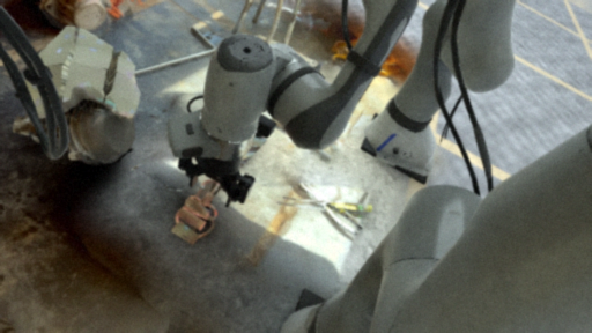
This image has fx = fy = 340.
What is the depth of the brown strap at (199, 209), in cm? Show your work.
Real size ≈ 6.6 cm
Edge pixels: (185, 201), (214, 219)
Size in the image = √((214 − 185)² + (219 − 201)²) = 34 px
Distance from the camera = focal length × real size / size in the image = 340 × 6.6 / 34 = 66.0 cm
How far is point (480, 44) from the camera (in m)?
0.646
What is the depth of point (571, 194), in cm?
18.8
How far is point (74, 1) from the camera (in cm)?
74.7
